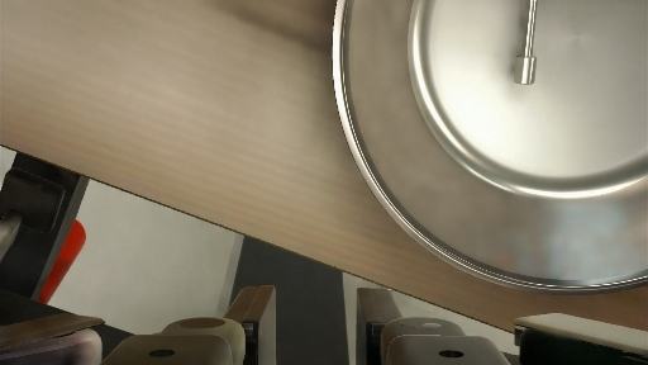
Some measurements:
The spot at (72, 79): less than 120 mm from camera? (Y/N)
N
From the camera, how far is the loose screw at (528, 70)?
185 mm
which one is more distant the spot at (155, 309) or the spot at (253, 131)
the spot at (155, 309)
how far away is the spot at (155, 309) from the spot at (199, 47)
892 mm
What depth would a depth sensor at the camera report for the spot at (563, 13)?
187 mm
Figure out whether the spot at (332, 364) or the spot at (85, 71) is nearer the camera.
the spot at (85, 71)
